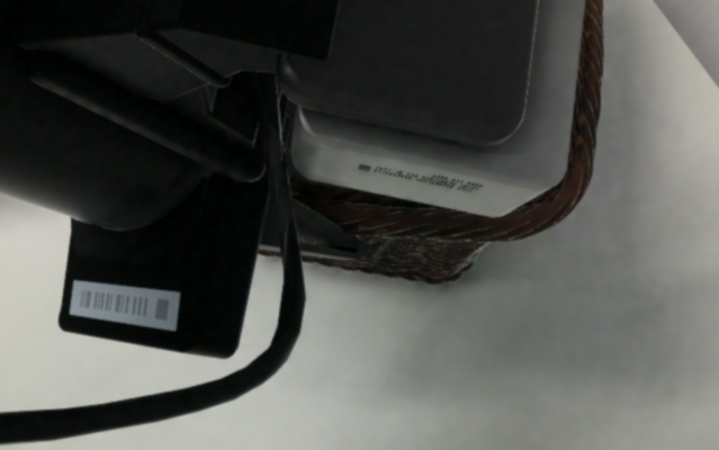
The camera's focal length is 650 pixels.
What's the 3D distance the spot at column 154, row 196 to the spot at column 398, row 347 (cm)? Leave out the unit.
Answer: 18.1
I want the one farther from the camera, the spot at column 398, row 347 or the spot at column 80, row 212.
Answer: spot at column 398, row 347
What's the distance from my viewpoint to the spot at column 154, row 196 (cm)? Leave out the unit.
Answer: 14.1
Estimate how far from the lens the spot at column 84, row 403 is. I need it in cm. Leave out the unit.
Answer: 28.0
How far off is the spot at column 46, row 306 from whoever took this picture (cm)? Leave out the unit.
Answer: 30.4
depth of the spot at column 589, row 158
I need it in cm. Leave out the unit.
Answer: 23.0
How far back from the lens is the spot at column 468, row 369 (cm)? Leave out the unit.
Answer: 29.4
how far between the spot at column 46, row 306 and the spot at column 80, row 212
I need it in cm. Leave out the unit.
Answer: 18.7
